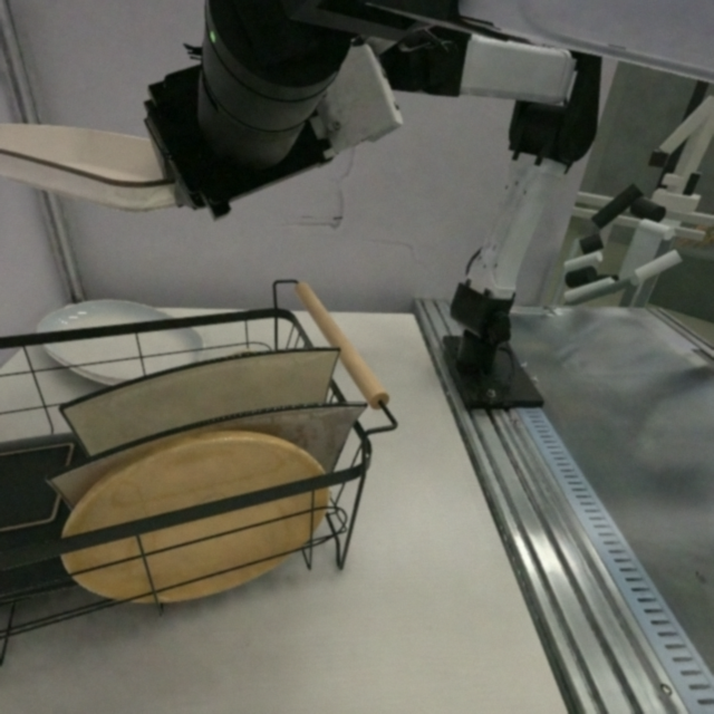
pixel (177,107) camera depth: 263 millimeters
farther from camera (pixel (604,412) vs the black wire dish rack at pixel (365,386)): pixel (604,412)
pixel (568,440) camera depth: 669 millimeters
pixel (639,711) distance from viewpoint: 387 millimeters
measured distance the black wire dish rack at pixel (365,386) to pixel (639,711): 354 millimeters
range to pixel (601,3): 123 millimeters
